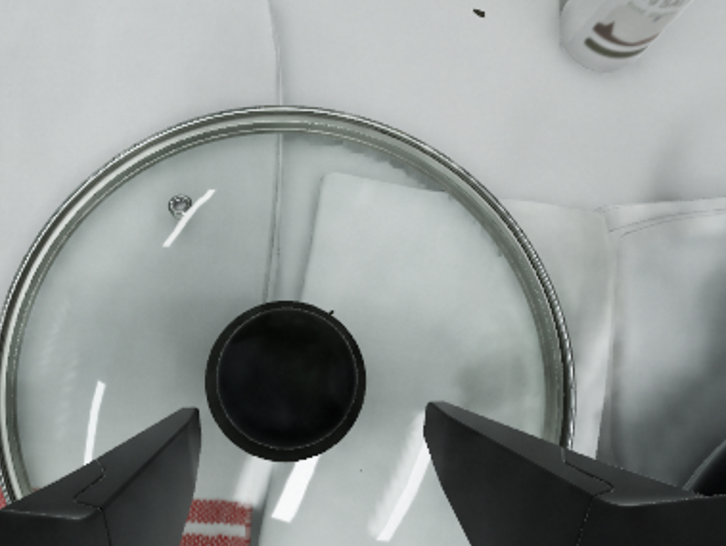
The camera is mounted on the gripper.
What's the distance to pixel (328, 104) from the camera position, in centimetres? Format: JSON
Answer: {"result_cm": 23.2}
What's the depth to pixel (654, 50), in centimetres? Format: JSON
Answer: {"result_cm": 27.8}
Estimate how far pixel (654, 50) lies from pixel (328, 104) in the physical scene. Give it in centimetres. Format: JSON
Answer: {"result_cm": 16.2}
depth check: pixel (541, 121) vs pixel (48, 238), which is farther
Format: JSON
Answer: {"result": "pixel (541, 121)"}
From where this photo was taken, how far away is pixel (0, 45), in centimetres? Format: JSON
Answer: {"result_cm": 19.6}
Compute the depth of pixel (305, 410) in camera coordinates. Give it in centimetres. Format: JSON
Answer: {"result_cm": 12.1}
